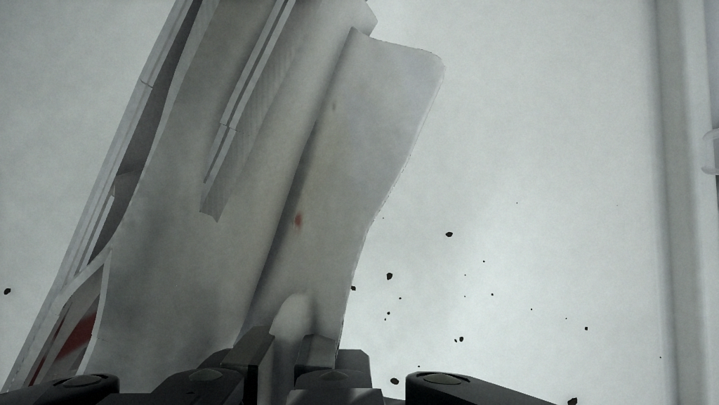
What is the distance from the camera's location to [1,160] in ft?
1.112

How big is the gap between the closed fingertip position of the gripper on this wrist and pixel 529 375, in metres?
0.233

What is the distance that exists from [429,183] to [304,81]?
20.9 cm

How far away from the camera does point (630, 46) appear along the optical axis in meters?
0.337

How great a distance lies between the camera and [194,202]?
0.404 ft

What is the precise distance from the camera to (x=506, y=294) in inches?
13.42

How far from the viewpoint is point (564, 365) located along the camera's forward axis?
34.2 centimetres

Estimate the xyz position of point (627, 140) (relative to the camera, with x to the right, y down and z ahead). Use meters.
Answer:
(0.150, -0.034, 0.338)

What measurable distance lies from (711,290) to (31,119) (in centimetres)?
37.9

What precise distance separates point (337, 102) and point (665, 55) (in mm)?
258

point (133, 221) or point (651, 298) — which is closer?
point (133, 221)

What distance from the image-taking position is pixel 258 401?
110 mm

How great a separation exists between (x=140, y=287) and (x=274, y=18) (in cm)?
5.9

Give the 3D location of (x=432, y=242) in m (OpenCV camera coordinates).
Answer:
(0.041, 0.022, 0.340)

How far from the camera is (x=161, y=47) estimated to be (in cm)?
12.2

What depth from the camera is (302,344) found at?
12.4 centimetres

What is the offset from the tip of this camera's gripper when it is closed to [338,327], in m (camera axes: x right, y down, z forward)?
(0.011, -0.012, -0.016)

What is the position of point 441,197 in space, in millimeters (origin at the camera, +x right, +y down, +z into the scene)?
(46, -3, 339)

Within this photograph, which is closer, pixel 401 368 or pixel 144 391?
pixel 144 391

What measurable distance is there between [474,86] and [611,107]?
3.06 inches

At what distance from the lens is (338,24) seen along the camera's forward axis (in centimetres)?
13.9

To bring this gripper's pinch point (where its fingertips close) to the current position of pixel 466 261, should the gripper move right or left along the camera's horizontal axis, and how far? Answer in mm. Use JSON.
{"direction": "right", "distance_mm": 75}

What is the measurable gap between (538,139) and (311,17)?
242mm

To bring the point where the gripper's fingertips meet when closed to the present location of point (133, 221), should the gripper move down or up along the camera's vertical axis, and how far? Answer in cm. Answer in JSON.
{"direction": "up", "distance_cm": 3.5}
